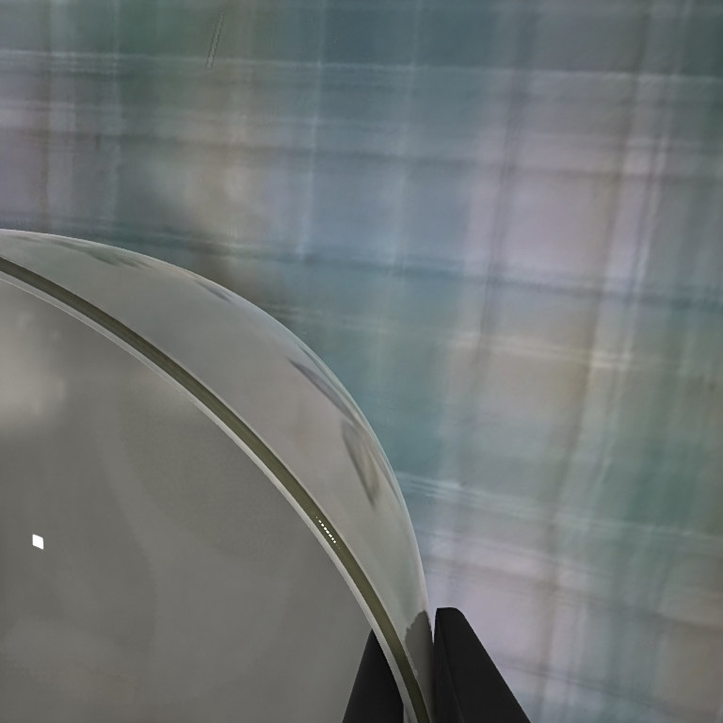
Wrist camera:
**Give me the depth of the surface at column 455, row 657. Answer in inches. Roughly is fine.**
It's roughly 3 inches from the lens.

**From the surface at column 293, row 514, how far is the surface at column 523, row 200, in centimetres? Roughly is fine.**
approx 13 centimetres

